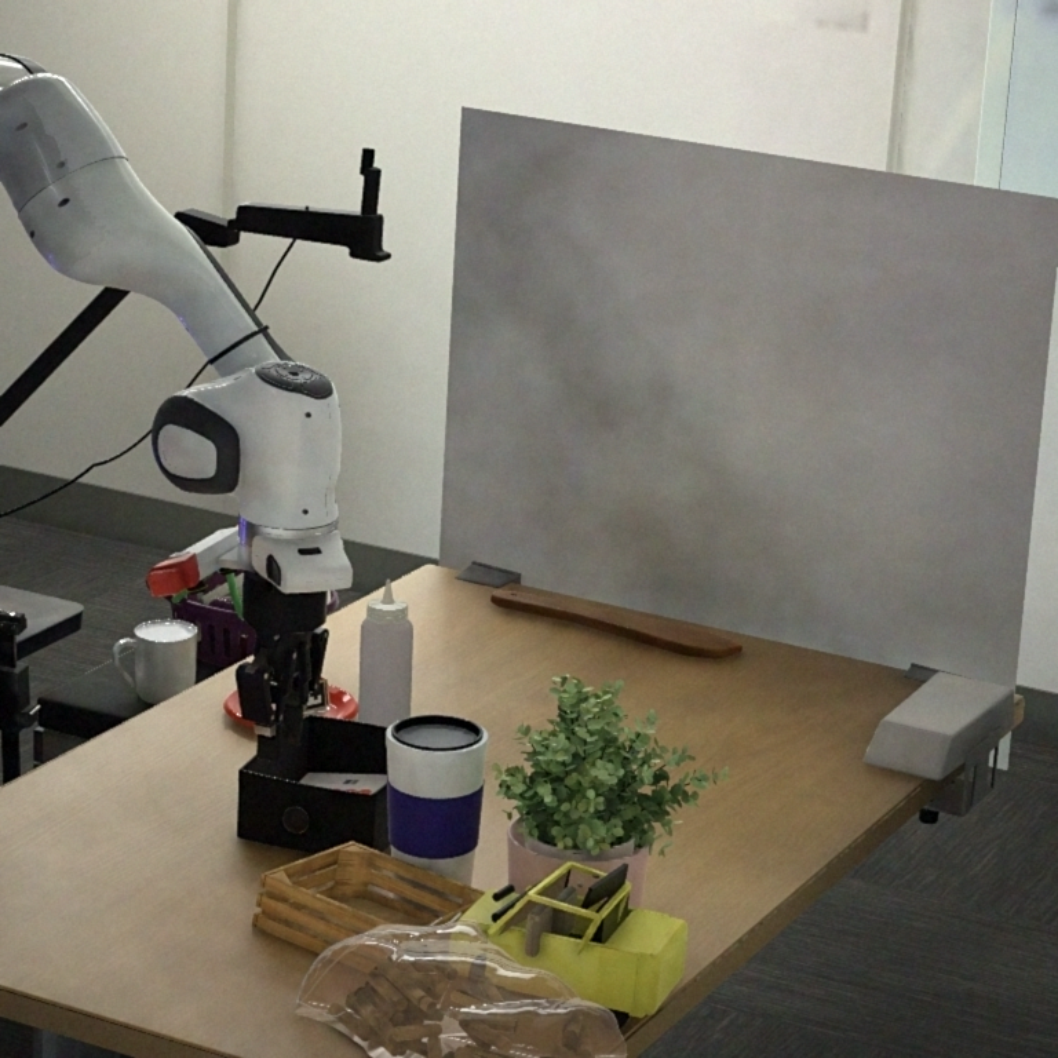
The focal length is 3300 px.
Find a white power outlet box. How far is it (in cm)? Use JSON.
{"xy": [955, 715], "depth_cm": 330.3}
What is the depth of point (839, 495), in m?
3.58
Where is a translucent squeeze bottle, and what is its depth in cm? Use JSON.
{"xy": [391, 664], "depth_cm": 316.1}
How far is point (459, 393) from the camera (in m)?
3.77
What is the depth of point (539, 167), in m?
3.65
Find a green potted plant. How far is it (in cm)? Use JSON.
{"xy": [569, 807], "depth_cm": 281.9}
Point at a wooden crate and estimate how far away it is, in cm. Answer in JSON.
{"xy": [328, 922], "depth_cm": 279.7}
